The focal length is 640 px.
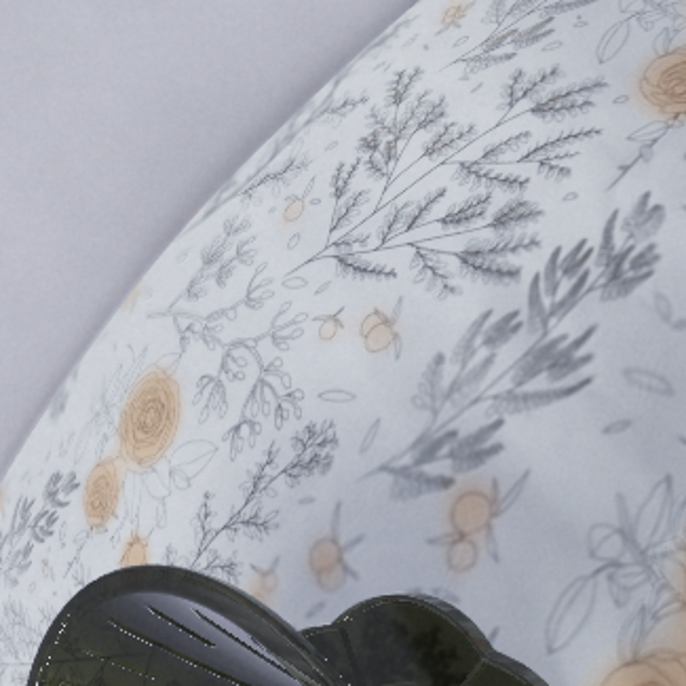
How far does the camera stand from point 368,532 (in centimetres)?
17.1

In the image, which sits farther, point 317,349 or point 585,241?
point 317,349

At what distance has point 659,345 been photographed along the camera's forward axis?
0.142 m

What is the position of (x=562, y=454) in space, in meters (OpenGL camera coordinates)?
(0.053, -0.027, -0.147)

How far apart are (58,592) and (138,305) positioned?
0.431ft

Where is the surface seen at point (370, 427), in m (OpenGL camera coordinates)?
(0.008, -0.024, -0.182)

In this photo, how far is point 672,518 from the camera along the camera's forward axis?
0.126m

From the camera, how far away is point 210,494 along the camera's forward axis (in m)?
0.212

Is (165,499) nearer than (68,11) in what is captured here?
No

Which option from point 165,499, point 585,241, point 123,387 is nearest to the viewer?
point 585,241

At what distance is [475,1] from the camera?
0.220 meters

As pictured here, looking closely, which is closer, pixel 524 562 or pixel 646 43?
pixel 524 562

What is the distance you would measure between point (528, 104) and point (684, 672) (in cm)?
16.9

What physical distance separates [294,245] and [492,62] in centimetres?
9.5

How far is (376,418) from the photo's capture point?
0.597ft

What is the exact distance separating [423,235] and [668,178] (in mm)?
75

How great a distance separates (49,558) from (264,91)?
0.222 metres

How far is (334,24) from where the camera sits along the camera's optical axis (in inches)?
9.28

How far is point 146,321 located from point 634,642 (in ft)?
0.718

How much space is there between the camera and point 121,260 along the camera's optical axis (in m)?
0.267

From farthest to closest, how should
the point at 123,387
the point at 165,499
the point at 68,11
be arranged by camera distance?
the point at 123,387
the point at 165,499
the point at 68,11

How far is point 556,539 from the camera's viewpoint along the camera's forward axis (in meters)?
0.140

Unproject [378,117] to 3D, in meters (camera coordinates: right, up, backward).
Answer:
(0.011, 0.083, -0.226)
